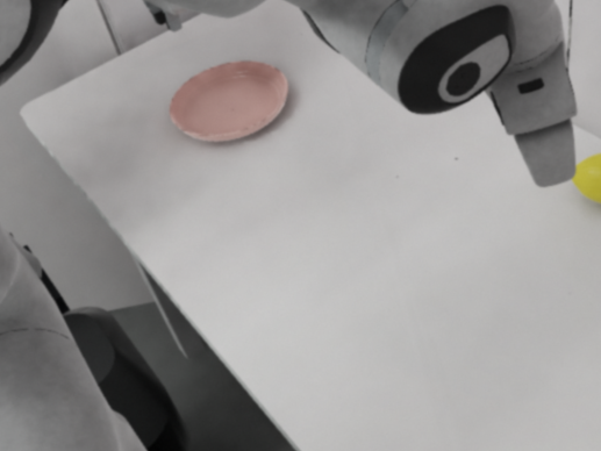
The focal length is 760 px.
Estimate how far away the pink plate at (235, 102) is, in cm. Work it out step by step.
Real size ≈ 19.6 cm
Opposite edges: (169, 116), (288, 86)
Apparent size = √((288 - 169)² + (116 - 86)²) = 123 px
Distance from the camera = focal length × real size / apparent size = 760 × 19.6 / 123 = 121.1 cm
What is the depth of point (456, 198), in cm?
101.9
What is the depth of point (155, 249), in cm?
103.5
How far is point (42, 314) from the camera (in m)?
0.550
